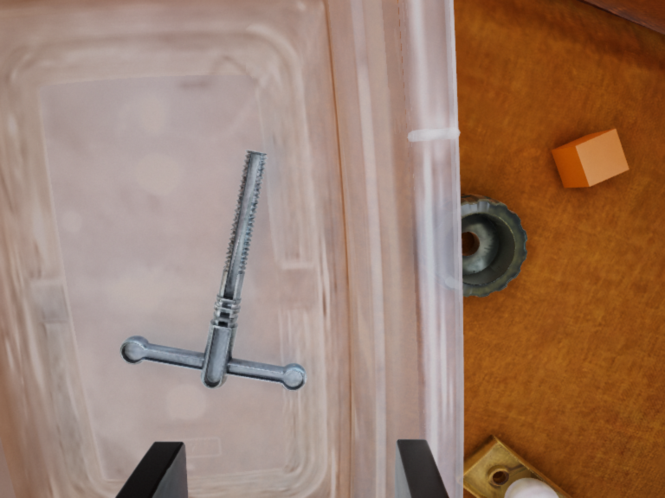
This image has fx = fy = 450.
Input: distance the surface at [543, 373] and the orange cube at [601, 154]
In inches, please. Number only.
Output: 5.8
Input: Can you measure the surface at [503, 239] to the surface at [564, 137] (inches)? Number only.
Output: 3.0
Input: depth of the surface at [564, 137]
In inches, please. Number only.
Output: 10.9
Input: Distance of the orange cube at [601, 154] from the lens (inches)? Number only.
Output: 10.0
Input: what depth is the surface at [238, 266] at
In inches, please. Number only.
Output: 10.6
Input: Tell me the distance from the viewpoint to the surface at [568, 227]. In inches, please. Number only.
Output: 11.3
